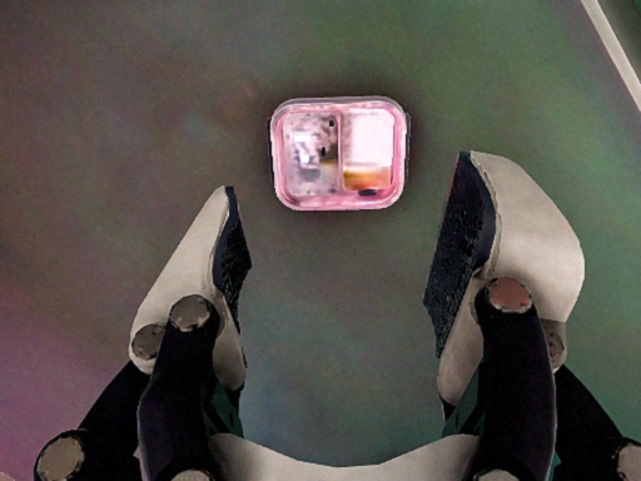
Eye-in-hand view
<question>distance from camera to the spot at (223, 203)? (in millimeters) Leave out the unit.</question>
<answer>114</answer>
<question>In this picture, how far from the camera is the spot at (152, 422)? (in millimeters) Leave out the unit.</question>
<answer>64</answer>
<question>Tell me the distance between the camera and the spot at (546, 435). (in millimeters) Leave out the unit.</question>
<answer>62</answer>
